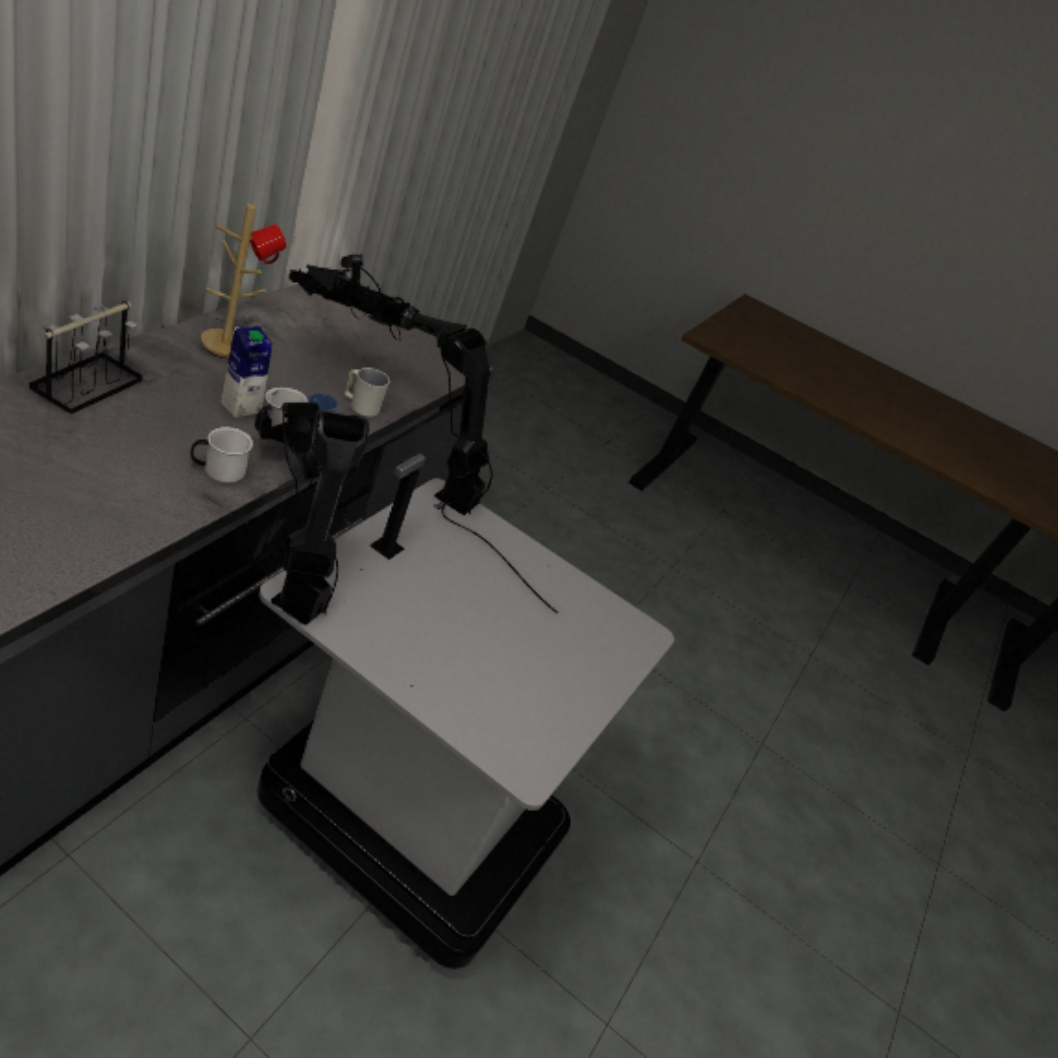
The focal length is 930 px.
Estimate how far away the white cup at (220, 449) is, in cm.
203.2
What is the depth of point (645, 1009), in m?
2.273
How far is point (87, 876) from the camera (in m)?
2.174
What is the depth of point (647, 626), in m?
2.171
